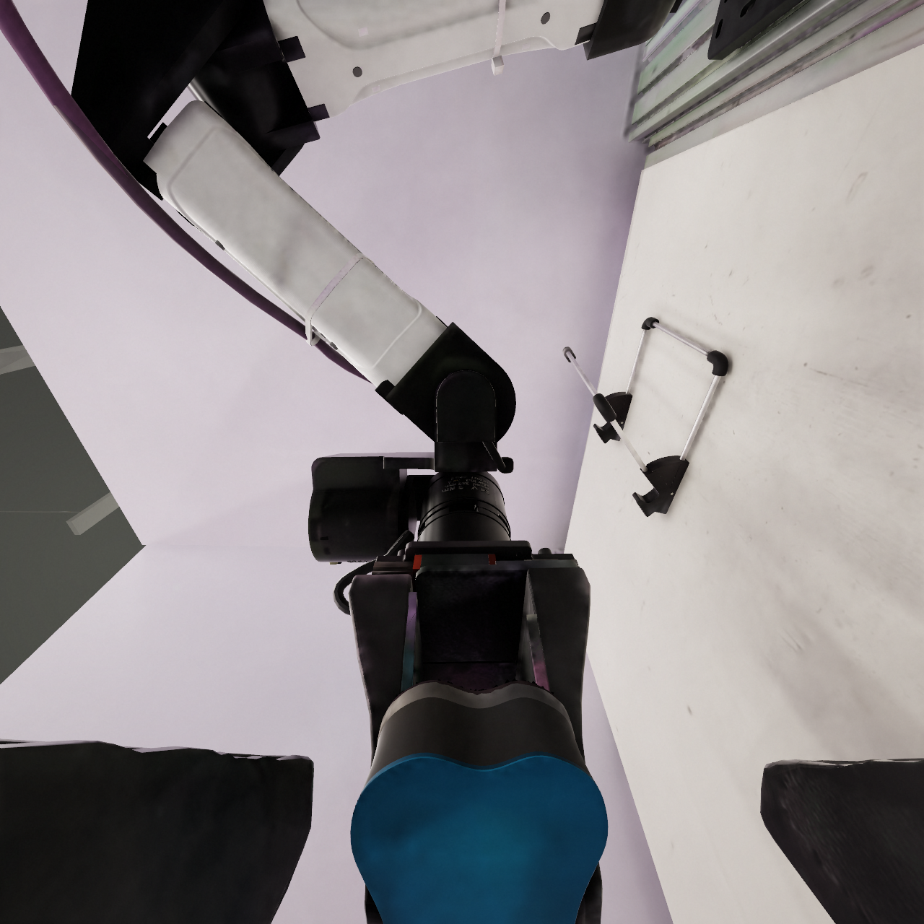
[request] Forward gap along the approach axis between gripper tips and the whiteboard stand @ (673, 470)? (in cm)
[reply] Approximately 29.8 cm
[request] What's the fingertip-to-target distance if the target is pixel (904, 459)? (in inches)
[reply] Approximately 10.0 in
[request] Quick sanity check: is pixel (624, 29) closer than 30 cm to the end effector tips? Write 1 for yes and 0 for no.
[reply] 0
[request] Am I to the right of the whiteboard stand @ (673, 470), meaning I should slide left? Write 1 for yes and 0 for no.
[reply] 0
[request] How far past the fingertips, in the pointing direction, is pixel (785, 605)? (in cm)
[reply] Approximately 18.5 cm
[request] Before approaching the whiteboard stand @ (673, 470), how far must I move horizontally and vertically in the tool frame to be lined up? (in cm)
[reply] 20.1 cm to the right, 3.3 cm up
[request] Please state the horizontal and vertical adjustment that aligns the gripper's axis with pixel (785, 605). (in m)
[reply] 0.215 m to the right, 0.056 m down
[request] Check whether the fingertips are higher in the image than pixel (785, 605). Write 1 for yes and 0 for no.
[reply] 0
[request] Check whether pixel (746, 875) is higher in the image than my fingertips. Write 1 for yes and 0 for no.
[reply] 0
